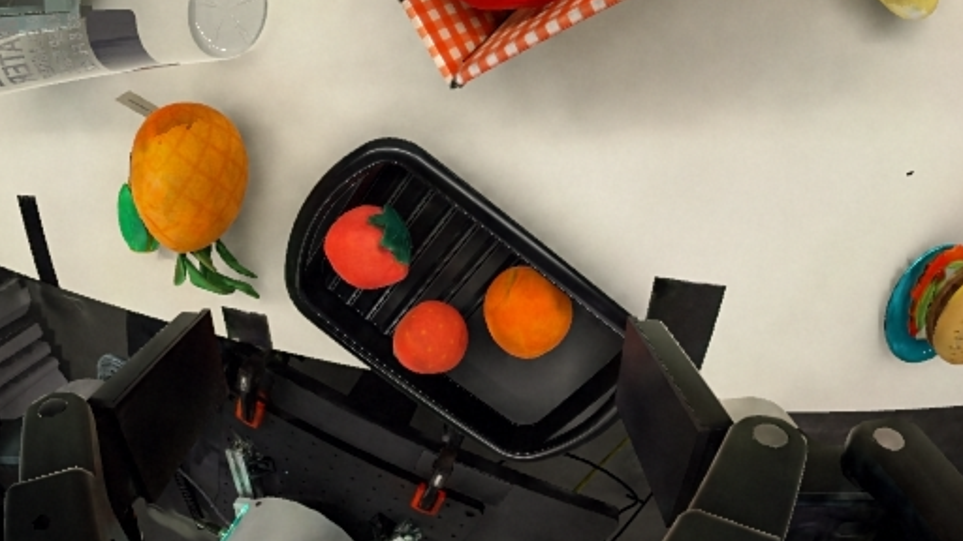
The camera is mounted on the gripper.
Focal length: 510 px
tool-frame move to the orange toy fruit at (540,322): Right: 55 millimeters / down: 78 millimeters / forward: 163 millimeters
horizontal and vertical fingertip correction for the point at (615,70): Right: 98 millimeters / up: 67 millimeters
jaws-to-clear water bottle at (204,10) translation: Left: 136 millimeters / up: 106 millimeters / forward: 162 millimeters
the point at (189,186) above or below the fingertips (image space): Above
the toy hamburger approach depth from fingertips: 107 millimeters
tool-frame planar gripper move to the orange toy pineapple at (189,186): Left: 160 millimeters / up: 2 millimeters
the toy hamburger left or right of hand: Right
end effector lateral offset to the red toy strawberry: Left: 40 millimeters
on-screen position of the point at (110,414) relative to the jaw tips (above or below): Below
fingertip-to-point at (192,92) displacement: Left: 198 millimeters / up: 61 millimeters / forward: 252 millimeters
